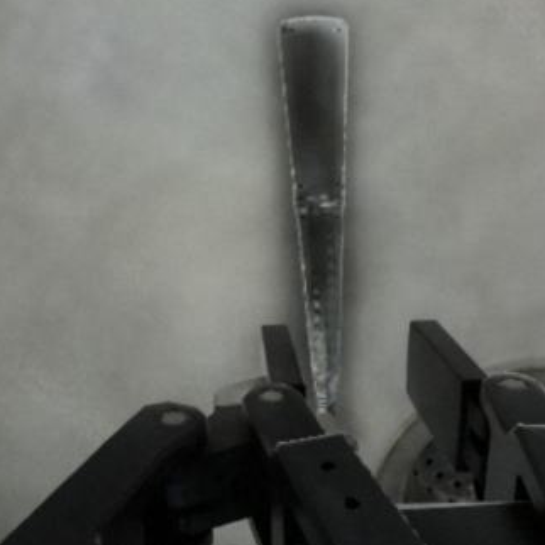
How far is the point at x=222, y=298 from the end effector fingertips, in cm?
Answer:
5.3 centimeters
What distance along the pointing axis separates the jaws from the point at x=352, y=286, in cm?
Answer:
4.4 centimeters
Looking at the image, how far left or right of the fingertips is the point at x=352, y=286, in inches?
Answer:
Right by 0.4 inches
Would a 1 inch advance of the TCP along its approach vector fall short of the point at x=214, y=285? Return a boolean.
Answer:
True
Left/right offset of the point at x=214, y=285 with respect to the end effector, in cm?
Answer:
Left by 3.5 centimeters
